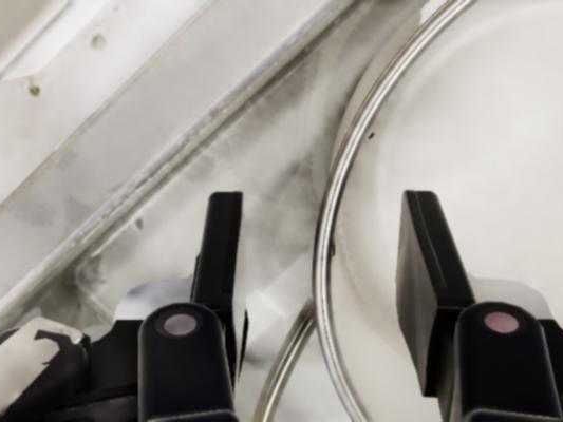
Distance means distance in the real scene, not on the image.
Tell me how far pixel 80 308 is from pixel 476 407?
136mm

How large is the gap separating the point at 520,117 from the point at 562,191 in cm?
2.4

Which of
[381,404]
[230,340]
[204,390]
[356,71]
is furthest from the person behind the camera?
[356,71]

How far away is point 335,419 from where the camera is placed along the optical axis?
0.701ft

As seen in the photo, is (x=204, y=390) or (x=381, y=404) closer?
(x=204, y=390)

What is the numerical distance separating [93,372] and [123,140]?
0.126ft

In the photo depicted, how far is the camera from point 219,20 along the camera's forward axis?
11.1 centimetres

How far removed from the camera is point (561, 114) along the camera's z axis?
7.24 inches

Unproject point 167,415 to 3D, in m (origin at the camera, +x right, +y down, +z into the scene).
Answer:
(-0.014, 0.025, 0.086)

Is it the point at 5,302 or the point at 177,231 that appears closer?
the point at 5,302

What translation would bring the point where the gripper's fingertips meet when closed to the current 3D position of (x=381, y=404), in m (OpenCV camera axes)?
(0.014, 0.037, 0.007)

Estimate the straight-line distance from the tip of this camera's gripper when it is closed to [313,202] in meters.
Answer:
0.04

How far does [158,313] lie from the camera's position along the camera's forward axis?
0.338ft

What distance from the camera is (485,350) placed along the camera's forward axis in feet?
0.31

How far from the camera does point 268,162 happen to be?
18.9cm

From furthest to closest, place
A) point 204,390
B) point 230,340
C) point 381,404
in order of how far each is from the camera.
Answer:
point 381,404 → point 230,340 → point 204,390

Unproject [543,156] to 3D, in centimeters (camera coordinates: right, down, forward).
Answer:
(6.9, -1.4, 18.7)

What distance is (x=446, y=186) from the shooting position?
0.19m

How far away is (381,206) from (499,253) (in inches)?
1.40

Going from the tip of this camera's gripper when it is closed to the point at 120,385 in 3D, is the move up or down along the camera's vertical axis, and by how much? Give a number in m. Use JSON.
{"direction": "down", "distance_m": 0.019}

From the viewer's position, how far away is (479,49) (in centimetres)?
17.9

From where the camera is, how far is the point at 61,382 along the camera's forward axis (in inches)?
3.63

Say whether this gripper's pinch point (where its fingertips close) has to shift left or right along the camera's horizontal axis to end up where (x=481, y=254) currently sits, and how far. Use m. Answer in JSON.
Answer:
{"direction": "right", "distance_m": 0.047}

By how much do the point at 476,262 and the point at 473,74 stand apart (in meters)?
0.05

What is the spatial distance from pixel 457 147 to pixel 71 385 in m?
0.12

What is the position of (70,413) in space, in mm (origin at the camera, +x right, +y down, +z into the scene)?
(-28, 27, 95)

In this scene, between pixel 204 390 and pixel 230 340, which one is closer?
pixel 204 390
